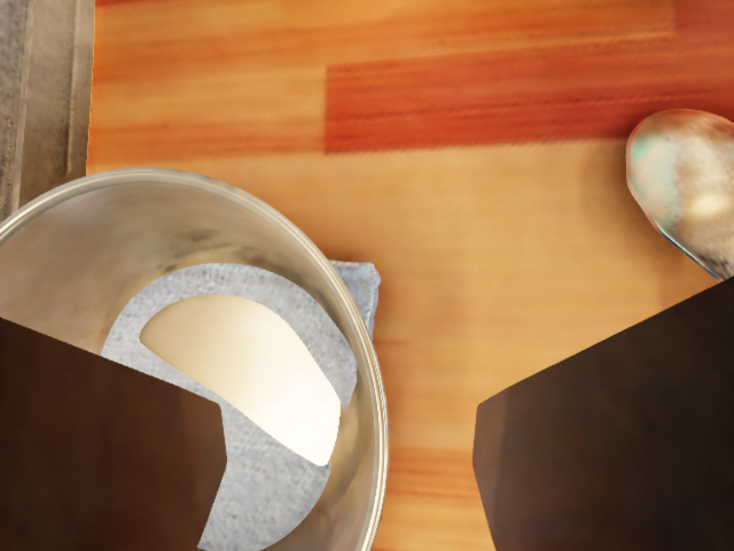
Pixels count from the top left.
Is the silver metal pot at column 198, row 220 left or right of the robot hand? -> Left.
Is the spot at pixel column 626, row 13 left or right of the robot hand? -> Right.
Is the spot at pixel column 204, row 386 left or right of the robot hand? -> Left.
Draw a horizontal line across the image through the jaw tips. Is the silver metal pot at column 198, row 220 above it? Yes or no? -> Yes.
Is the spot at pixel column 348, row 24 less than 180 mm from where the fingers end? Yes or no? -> Yes.
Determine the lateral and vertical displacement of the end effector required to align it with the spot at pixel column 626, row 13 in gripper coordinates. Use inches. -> Right: 3.1 in / up: 2.7 in.
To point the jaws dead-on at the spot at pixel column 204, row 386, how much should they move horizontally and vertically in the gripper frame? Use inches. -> Left: 1.8 in / down: 1.4 in.
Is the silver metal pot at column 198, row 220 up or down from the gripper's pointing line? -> Up.
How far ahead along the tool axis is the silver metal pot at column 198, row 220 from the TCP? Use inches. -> 2.8 in.
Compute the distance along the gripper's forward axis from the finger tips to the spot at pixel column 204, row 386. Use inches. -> 2.6 in.
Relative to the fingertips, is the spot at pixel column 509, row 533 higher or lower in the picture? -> Lower.
